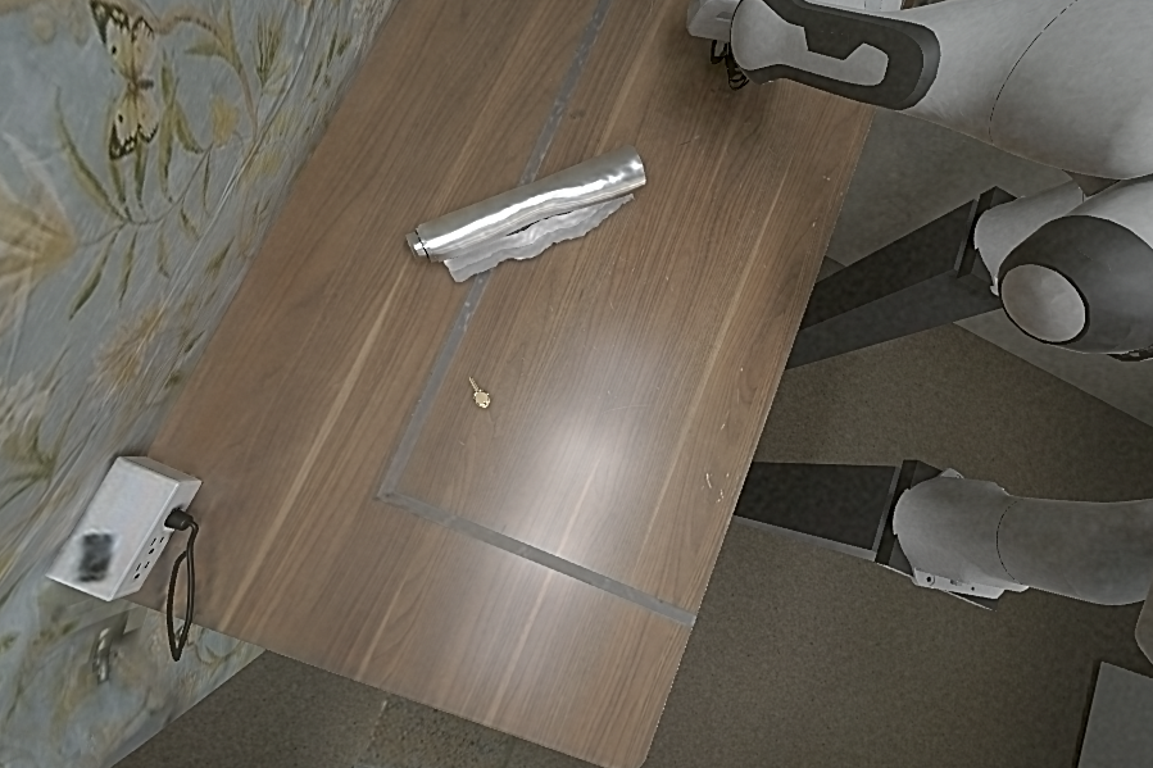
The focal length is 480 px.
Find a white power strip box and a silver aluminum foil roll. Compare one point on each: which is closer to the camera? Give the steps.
White power strip box: at (118, 567), depth ~ 51.6 cm
Silver aluminum foil roll: at (607, 181), depth ~ 65.7 cm
Comparison: 51.6 < 65.7
Closer: white power strip box
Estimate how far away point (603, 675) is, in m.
0.65
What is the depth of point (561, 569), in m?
0.65
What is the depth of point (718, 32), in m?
0.67
